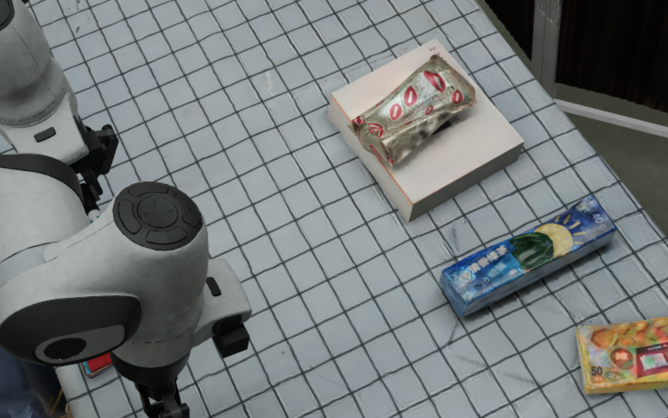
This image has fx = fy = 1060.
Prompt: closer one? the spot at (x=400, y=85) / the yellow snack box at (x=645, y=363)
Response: yellow snack box at (x=645, y=363)

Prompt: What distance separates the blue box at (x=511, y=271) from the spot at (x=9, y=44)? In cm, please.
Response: 59

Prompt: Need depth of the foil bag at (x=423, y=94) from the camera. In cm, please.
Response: 133

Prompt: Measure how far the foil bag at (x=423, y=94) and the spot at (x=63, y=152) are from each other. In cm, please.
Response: 47

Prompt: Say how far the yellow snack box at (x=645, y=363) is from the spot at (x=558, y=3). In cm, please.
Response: 86

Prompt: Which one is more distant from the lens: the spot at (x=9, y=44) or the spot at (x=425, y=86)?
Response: spot at (x=425, y=86)

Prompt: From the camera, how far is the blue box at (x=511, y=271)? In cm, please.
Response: 121

